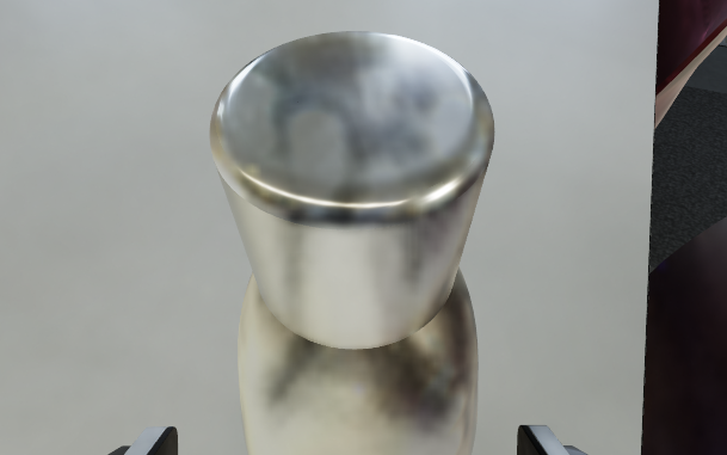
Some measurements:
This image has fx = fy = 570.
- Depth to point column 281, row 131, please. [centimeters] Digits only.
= 7.6
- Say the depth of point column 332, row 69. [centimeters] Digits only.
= 8.5
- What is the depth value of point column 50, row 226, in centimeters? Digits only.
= 39.5
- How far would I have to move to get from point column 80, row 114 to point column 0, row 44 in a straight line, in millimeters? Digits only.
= 155
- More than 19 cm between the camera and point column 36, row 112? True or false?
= true
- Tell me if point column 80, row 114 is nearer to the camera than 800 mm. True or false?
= true
